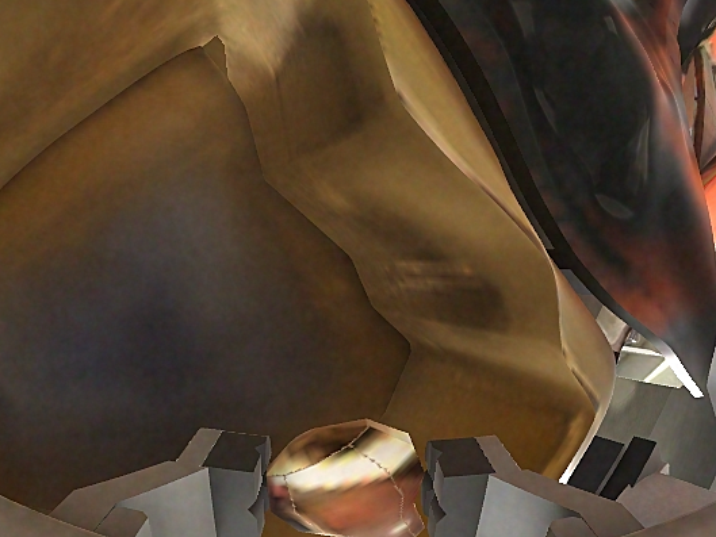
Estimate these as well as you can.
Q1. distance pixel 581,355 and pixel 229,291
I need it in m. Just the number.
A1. 0.11

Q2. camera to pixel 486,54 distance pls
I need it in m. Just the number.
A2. 0.09

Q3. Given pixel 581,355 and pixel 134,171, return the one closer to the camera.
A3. pixel 581,355

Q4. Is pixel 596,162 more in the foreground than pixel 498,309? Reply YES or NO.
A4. NO

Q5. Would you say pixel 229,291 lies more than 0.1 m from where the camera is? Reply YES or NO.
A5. YES

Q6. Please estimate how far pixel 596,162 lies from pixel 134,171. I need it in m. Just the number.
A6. 0.19

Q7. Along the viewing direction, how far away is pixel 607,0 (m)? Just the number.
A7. 0.13

